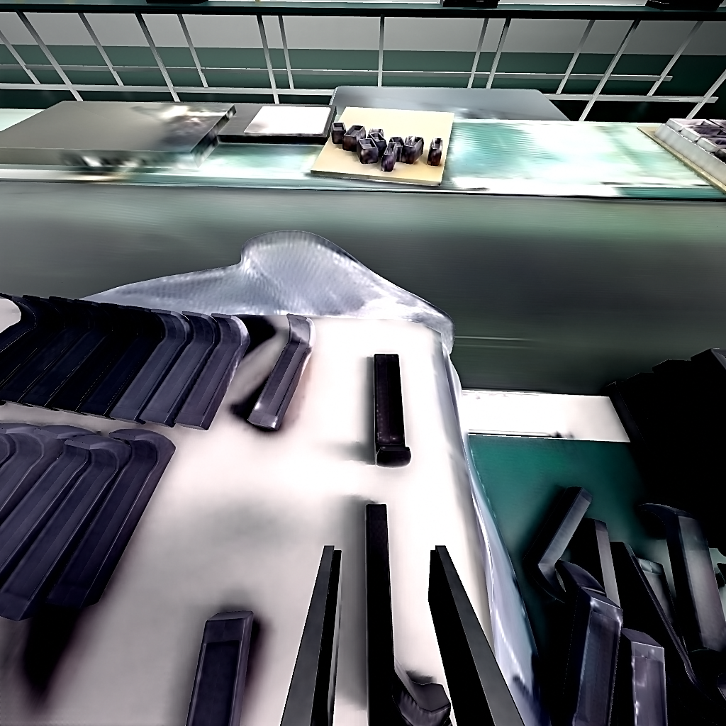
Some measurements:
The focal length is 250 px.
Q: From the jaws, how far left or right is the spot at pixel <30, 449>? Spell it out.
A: Left two hundred fifty millimetres.
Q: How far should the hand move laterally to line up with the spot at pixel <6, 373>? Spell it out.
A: Left three hundred thirteen millimetres.
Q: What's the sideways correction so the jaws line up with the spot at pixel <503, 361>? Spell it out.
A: Right one hundred eighty-seven millimetres.
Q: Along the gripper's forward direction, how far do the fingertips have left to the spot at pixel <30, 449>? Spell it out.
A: Eighty-one millimetres.
